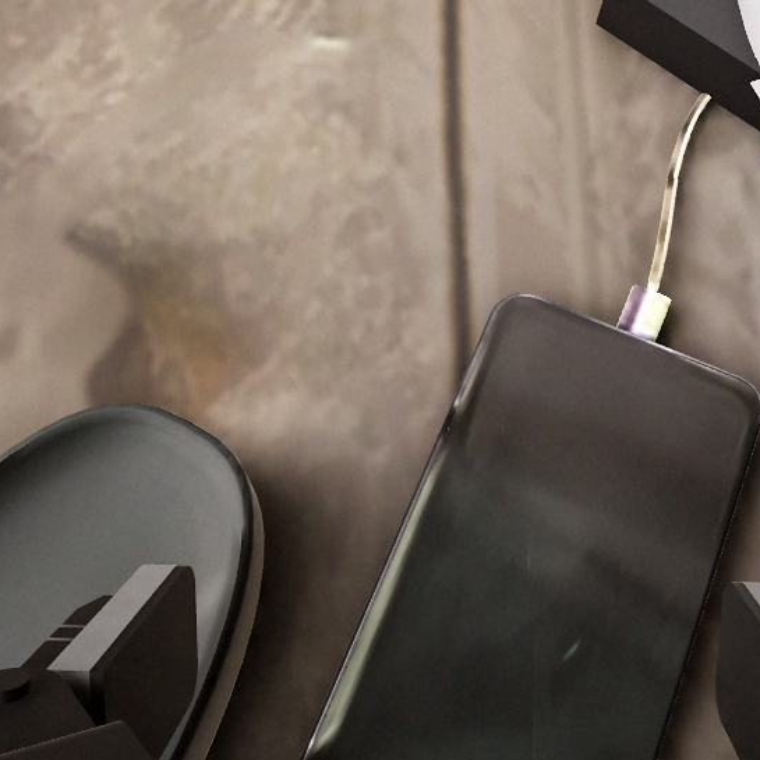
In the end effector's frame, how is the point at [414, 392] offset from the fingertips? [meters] Left 0.012m, up 0.018m and forward 0.095m.
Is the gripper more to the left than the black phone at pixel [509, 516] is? Yes.
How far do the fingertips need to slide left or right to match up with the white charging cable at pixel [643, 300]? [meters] Right 0.045m.
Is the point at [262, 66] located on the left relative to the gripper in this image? Yes.
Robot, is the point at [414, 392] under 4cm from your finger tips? No.
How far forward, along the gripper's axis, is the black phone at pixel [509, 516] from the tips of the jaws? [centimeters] About 7.2cm.
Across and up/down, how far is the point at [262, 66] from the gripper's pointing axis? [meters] Left 0.056m and up 0.101m.
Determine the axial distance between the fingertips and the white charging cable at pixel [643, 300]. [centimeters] About 10.5cm.
